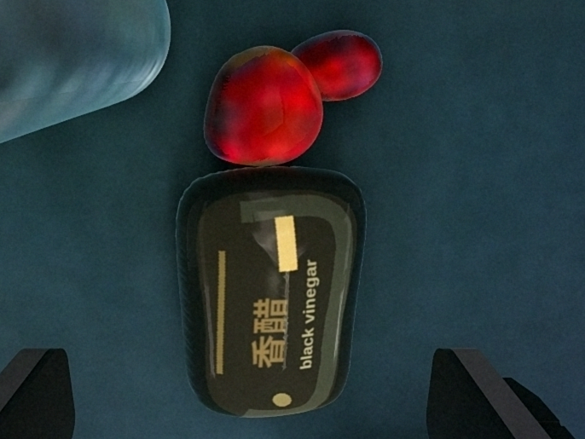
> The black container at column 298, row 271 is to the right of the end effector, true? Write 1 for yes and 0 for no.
1
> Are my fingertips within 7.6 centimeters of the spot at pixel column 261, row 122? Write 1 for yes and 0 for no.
1
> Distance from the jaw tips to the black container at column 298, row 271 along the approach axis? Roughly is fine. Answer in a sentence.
In the pointing direction, the distance still to close between the jaws and the black container at column 298, row 271 is 3 centimeters.
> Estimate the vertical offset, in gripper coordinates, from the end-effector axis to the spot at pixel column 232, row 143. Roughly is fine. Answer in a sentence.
The gripper's vertical error to the spot at pixel column 232, row 143, expressed in its own frame, is 4 centimeters up.
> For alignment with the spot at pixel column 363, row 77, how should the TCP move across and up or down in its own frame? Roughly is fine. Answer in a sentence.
The in-plane displacement from the gripper axis to the spot at pixel column 363, row 77 amounts to 3 centimeters to the right and 6 centimeters up.
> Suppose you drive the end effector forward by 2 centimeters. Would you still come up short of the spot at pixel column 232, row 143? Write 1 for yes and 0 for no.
1
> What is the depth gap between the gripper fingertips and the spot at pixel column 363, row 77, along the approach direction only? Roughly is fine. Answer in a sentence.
Measured along the approach axis, the fingertips are short of the spot at pixel column 363, row 77 by 4 centimeters.
